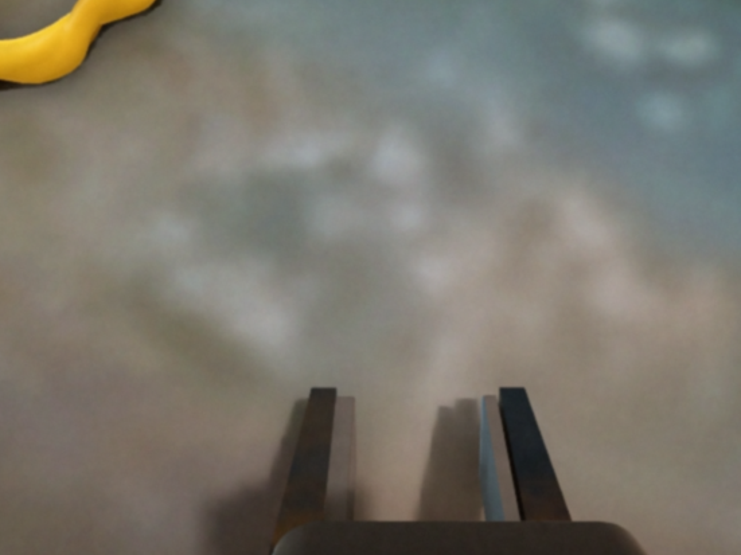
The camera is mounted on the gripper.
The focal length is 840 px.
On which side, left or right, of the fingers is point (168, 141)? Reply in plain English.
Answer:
The lateral correction needed for point (168, 141) is to the left.
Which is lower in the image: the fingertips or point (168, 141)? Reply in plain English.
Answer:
In the image, the fingertips appear lower than point (168, 141).
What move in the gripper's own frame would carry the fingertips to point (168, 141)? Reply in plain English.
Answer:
The TCP reaches point (168, 141) after a tool-frame translation of 5.0 cm to the left, 3.2 cm up and 5.4 cm forward.
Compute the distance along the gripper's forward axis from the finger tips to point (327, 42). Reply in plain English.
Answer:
Along where the gripper points, the separation between its tips and point (327, 42) is 6.7 cm.
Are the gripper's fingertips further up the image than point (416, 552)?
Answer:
Yes.
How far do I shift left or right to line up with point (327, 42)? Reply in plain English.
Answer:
The arm's lateral step to align the jaws with point (327, 42) is 1.8 cm to the left.
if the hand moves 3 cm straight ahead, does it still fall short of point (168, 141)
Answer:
yes
